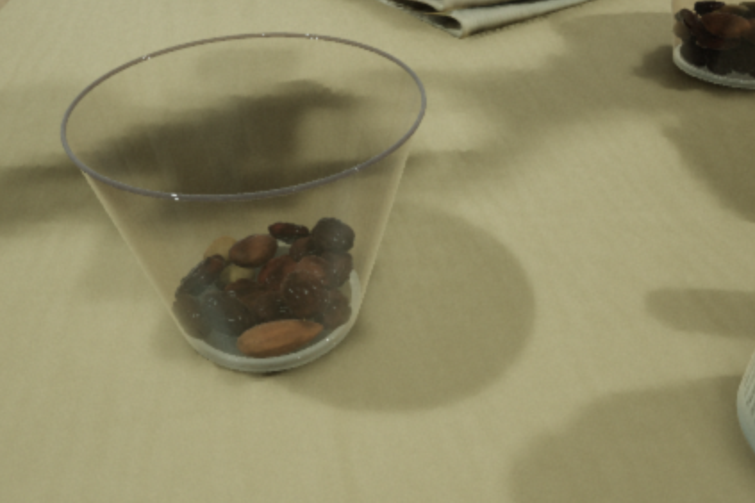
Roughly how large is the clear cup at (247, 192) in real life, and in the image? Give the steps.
Real size ≈ 8.3 cm
Opposite edges: (139, 262), (421, 81)
Size in the image = √((421 - 139)² + (262 - 81)²) = 335 px
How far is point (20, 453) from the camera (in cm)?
15.8
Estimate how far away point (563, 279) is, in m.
0.201
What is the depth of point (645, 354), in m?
0.175
